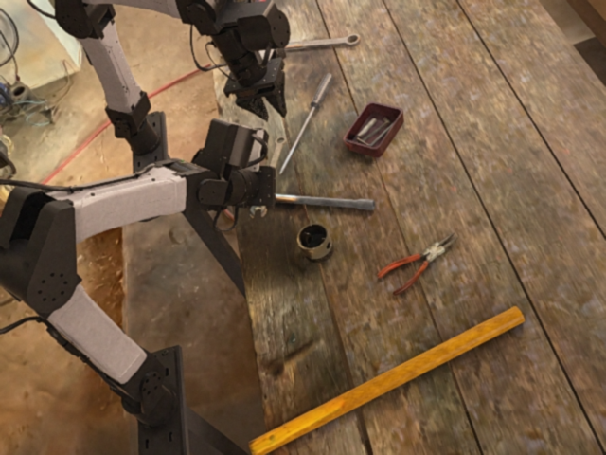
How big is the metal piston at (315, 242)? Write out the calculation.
Physical span ≈ 7.1 cm
Edges: (306, 224), (325, 261)
Span in pixels = sqrt((325 - 306)^2 + (261 - 224)^2) = 42 px
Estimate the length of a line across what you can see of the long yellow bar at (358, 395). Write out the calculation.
Physical span ≈ 44.0 cm
Edges: (251, 451), (521, 312)
Span in pixels = sqrt((521 - 251)^2 + (451 - 312)^2) = 304 px
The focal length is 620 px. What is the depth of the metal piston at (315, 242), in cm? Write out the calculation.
Distance from the camera = focal length * physical span / span in pixels = 620 * 7.1 / 42 = 104.8 cm
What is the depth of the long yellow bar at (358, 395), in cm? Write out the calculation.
Distance from the camera = focal length * physical span / span in pixels = 620 * 44.0 / 304 = 89.7 cm
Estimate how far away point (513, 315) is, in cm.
90.2
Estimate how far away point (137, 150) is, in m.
1.354
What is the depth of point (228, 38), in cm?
98.6
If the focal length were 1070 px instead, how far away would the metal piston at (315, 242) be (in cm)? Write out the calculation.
Distance from the camera = focal length * physical span / span in pixels = 1070 * 7.1 / 42 = 180.9 cm
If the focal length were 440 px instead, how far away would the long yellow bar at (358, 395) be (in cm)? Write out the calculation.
Distance from the camera = focal length * physical span / span in pixels = 440 * 44.0 / 304 = 63.7 cm
